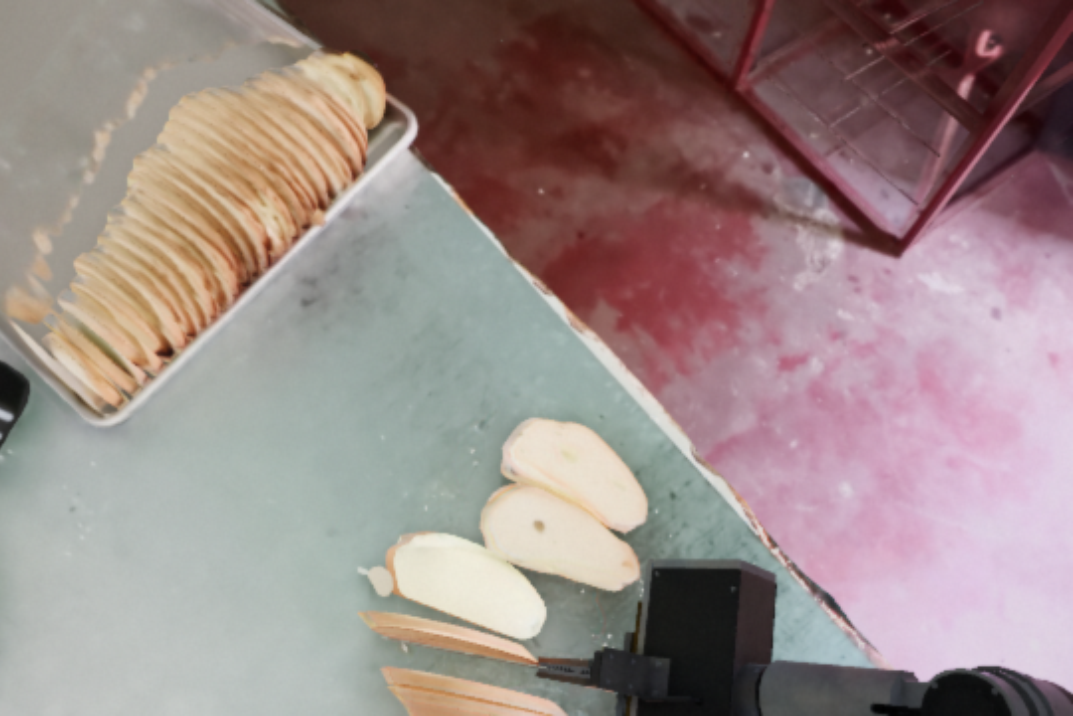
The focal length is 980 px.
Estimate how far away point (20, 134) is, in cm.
102.9
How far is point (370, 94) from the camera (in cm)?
96.7
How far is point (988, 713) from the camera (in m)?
0.501
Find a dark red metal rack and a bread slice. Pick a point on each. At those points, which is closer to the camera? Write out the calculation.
Dark red metal rack: at (1026, 72), depth ~ 134.8 cm
Bread slice: at (436, 633), depth ~ 73.1 cm
Depths: 73.1 < 134.8
Closer: bread slice
